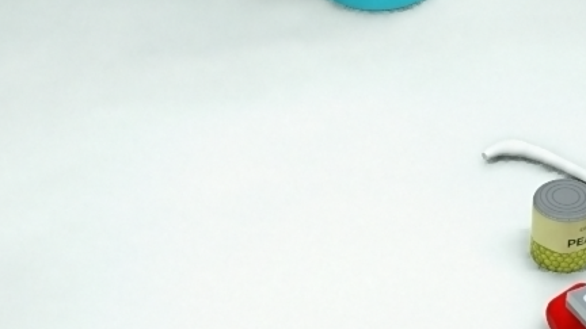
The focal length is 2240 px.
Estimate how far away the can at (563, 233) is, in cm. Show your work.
Actual span ~ 6.4 cm
Edges: (561, 273), (567, 178)
Span in the image = sqrt((567 - 561)**2 + (273 - 178)**2) = 95 px
Depth = focal length * actual span / span in the image = 2240 * 6.4 / 95 = 150.9 cm
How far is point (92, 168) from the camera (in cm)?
161.2
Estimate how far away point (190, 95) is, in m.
1.678
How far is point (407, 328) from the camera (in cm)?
147.3
